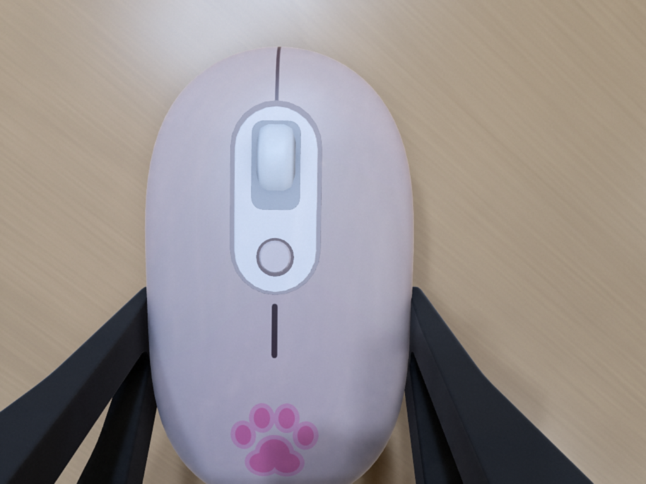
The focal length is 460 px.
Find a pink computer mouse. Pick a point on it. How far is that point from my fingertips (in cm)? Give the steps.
Where the fingertips would meet: at (283, 302), depth ≈ 11.5 cm
Pink computer mouse: at (296, 300), depth ≈ 9.5 cm
Forward = object depth - fingertip depth = 9.5 - 11.5 = -2.0 cm
Right of the fingertips ≈ 0.5 cm
Down from the fingertips ≈ -0.3 cm
Total distance = sqrt(forward^2 + right^2 + down^2) = sqrt((-2.0)^2 + 0.5^2 + (-0.3)^2) = 2.1 cm
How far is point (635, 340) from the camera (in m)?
0.17
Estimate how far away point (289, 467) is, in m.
0.10
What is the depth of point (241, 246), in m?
0.09
